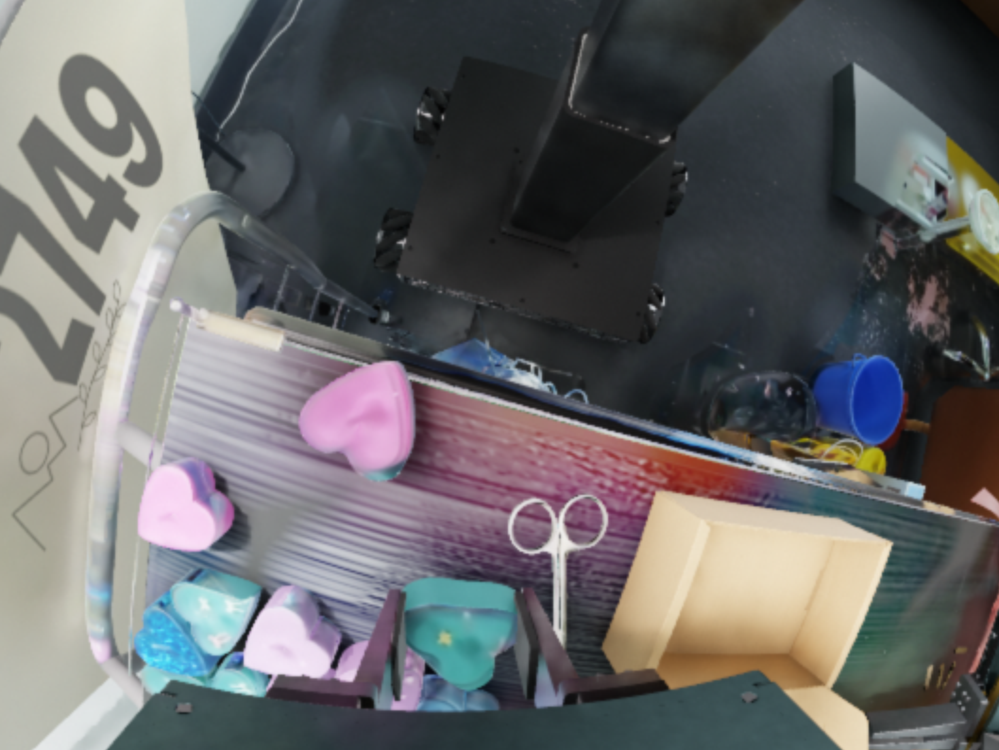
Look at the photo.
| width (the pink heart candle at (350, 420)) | 3.9cm |
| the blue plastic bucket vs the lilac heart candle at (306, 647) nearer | The lilac heart candle |
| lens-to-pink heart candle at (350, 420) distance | 18.9cm |
